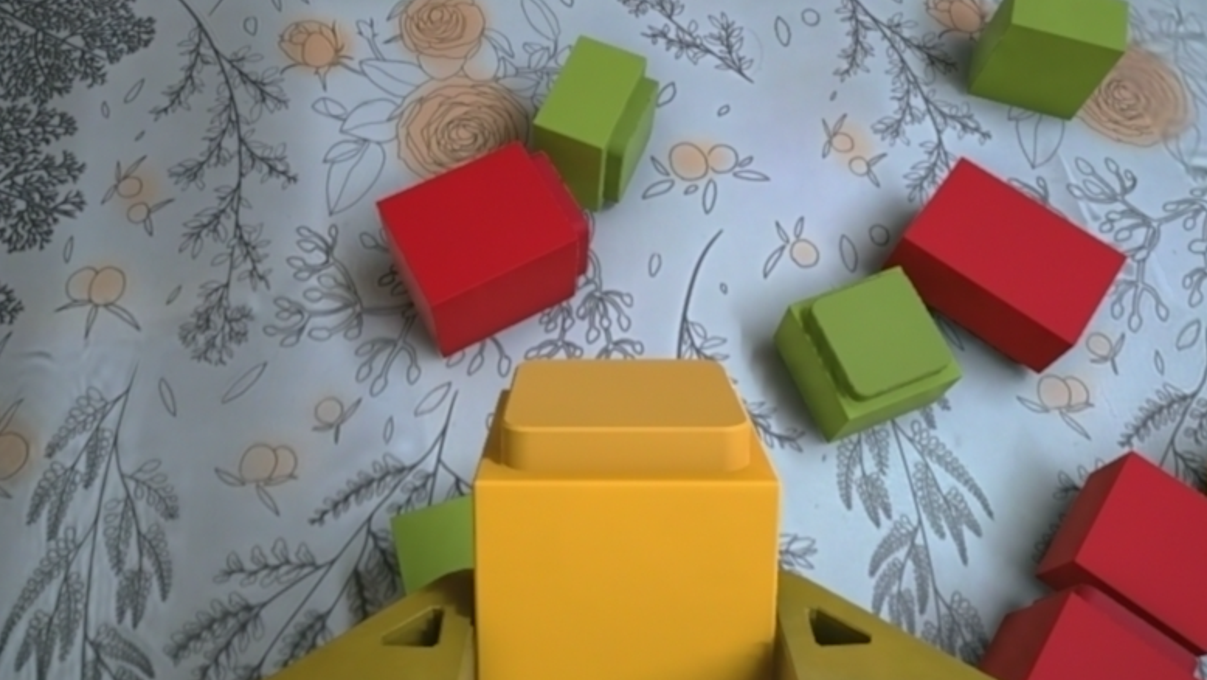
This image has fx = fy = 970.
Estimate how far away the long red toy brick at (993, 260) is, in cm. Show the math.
Physical size ~ 4.8 cm
Opposite edges: (918, 214), (1090, 320)
Size in pixels = sqrt((1090 - 918)**2 + (320 - 214)**2) = 202 px
Depth = focal length * physical size / size in pixels = 970 * 4.8 / 202 = 23.0 cm
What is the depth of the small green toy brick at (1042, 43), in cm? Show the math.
Physical size ~ 3.8 cm
Opposite edges: (985, 29), (1116, 63)
Size in pixels = sqrt((1116 - 985)**2 + (63 - 29)**2) = 135 px
Depth = focal length * physical size / size in pixels = 970 * 3.8 / 135 = 27.3 cm
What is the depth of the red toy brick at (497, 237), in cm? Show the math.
Physical size ~ 4.8 cm
Opposite edges: (403, 283), (575, 201)
Size in pixels = sqrt((575 - 403)**2 + (283 - 201)**2) = 191 px
Depth = focal length * physical size / size in pixels = 970 * 4.8 / 191 = 24.4 cm
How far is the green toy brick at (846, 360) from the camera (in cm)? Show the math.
Physical size ~ 3.7 cm
Opposite edges: (797, 386), (932, 318)
Size in pixels = sqrt((932 - 797)**2 + (386 - 318)**2) = 151 px
Depth = focal length * physical size / size in pixels = 970 * 3.7 / 151 = 23.8 cm
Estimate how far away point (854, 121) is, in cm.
28.7
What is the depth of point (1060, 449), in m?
0.245
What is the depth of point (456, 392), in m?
0.244
